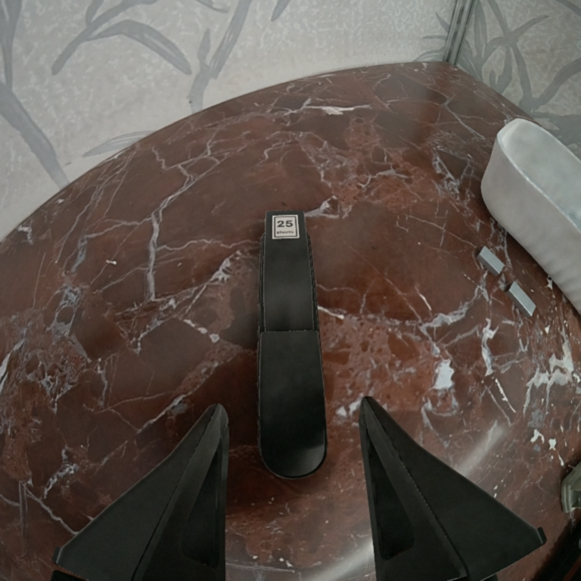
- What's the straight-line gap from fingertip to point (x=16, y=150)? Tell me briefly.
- Approximately 39.3 centimeters.
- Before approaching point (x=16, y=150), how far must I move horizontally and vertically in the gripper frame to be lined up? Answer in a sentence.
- The sideways and vertical offset from the gripper's axis to point (x=16, y=150) is 31.5 centimeters left and 14.6 centimeters up.
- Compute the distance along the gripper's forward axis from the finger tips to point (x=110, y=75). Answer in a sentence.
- I'd say 23.7 centimeters.
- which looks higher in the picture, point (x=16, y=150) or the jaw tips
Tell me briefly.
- Point (x=16, y=150) is higher in the picture.
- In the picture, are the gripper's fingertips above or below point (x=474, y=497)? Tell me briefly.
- In the picture, the gripper's fingertips are above point (x=474, y=497).
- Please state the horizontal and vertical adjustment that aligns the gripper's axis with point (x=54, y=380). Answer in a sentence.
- The gripper should go 17.8 centimeters left and 4.1 centimeters down.
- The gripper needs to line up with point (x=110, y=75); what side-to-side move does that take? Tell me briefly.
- Close to 19.7 centimeters left.
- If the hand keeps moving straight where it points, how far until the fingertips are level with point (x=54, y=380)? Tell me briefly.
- Around 4.2 centimeters to go.
